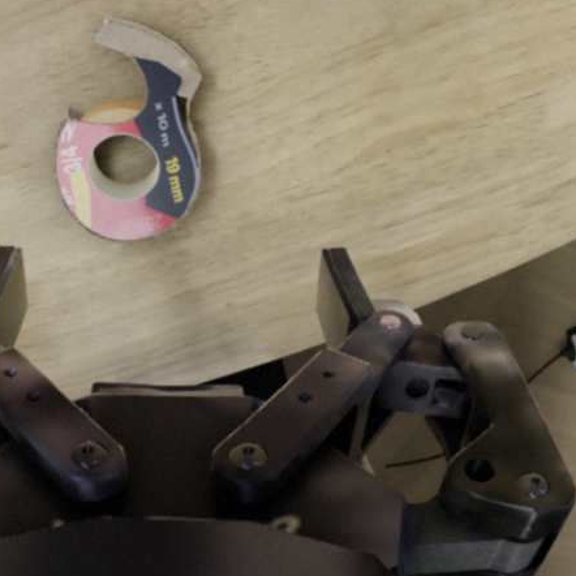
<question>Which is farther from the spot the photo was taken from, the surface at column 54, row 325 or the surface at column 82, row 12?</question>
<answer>surface at column 54, row 325</answer>
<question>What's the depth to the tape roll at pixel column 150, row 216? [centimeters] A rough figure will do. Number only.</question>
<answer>27</answer>
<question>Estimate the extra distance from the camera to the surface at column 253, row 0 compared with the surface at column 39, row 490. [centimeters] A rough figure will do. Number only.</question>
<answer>14</answer>
